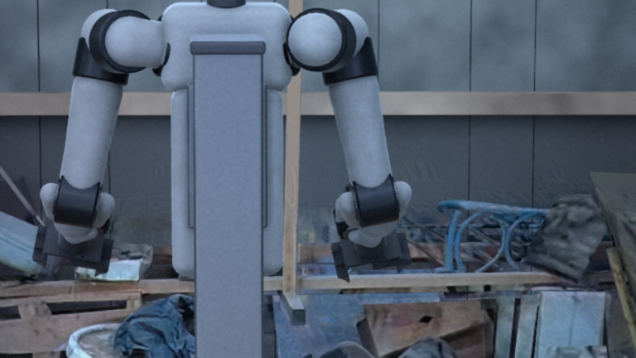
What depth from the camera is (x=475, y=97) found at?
18.791ft

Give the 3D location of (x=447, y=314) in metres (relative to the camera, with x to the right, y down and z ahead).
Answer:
(0.338, 0.353, 5.598)

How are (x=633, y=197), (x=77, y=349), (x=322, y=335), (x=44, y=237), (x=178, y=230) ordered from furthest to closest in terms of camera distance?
1. (x=322, y=335)
2. (x=633, y=197)
3. (x=77, y=349)
4. (x=44, y=237)
5. (x=178, y=230)

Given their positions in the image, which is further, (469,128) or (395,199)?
(469,128)

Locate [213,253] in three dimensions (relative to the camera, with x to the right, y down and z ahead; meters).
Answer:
(-0.153, 0.108, 3.140)

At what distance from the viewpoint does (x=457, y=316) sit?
5.60 meters

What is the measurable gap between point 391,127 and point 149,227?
0.71m

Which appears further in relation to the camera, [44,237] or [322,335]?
[322,335]

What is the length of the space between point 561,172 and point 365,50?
8.278 ft

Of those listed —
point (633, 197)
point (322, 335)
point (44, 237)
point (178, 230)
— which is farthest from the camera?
point (322, 335)

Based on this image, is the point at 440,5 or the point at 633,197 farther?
the point at 440,5

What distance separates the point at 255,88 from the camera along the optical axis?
122.30 inches

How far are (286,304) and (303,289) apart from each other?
0.333 feet

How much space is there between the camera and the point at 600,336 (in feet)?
17.74

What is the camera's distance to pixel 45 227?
3.84 meters

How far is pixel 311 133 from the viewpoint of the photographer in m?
5.77

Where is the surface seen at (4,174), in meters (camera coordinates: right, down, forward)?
(-0.805, -0.012, 5.511)

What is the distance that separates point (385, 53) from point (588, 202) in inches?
29.55

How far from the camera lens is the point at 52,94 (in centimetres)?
569.9

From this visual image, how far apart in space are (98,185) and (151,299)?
2.48 m

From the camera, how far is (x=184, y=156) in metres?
3.25

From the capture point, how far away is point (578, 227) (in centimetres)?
532.6

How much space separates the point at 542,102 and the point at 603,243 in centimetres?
43.3
